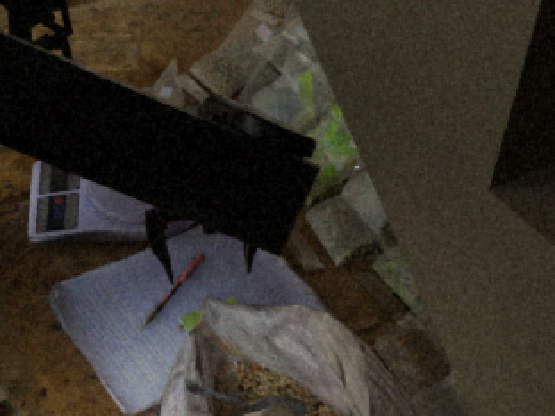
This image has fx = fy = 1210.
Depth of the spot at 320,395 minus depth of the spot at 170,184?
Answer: 347 mm
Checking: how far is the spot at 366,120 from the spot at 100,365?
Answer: 606 mm
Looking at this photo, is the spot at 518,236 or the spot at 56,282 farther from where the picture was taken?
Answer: The spot at 56,282
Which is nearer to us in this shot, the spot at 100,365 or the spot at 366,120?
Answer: The spot at 366,120
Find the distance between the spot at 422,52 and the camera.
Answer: 868 mm
